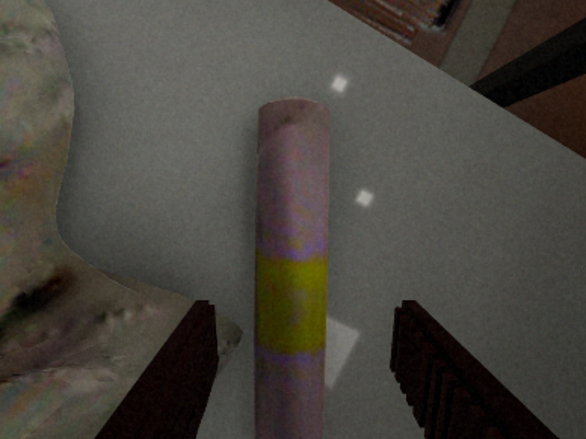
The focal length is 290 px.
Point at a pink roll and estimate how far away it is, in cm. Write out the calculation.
Pixel: (281, 388)
Edges: (253, 289), (327, 290)
Span in the image = sqrt((327 - 253)^2 + (290 - 289)^2) = 74 px
True span ≈ 3.0 cm
Distance from the camera = focal length * true span / span in the image = 290 * 3.0 / 74 = 11.8 cm
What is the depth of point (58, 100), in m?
0.11
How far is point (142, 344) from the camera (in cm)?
10.7
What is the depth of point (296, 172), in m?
0.11
